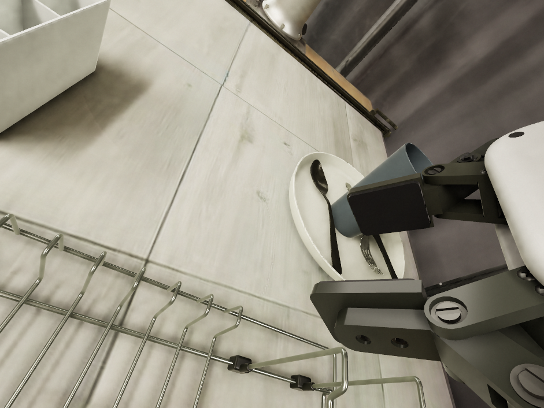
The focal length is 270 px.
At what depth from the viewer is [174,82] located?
1.215ft

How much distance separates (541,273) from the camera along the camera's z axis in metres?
0.063

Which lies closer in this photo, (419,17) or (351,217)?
(351,217)

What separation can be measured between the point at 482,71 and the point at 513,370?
796mm

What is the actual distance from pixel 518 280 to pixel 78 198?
28.1cm

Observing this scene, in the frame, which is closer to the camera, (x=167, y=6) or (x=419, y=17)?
(x=167, y=6)

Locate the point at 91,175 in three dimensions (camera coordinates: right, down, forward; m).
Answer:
(-0.161, -0.025, 0.246)

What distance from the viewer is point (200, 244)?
0.273 m

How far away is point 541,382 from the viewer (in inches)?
2.15

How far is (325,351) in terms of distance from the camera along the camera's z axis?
0.502ft

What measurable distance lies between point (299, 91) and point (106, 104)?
0.408m

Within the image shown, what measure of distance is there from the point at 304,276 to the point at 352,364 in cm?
11.5

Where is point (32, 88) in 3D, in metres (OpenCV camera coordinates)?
(-0.192, -0.092, 0.224)

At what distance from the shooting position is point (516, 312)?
0.211 feet

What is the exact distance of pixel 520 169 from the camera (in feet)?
0.298

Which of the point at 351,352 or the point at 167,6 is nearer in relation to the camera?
the point at 351,352

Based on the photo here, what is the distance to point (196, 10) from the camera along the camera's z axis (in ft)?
1.639
